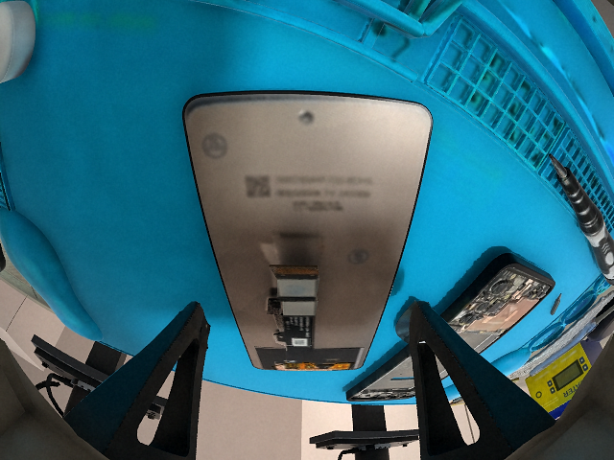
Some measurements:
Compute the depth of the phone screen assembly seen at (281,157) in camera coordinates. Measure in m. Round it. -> The phone screen assembly seen at (281,157) lies at roughly 0.08 m from the camera.
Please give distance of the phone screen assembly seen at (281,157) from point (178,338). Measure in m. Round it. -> distance from the phone screen assembly seen at (281,157) to point (178,338) is roughly 0.07 m
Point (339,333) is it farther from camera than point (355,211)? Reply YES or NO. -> YES.
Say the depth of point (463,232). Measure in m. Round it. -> The depth of point (463,232) is 0.10 m.
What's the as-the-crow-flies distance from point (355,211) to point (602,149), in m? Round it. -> The distance from point (355,211) to point (602,149) is 0.13 m.
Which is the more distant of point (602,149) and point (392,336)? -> Of point (602,149) and point (392,336), the camera is farther from point (392,336).
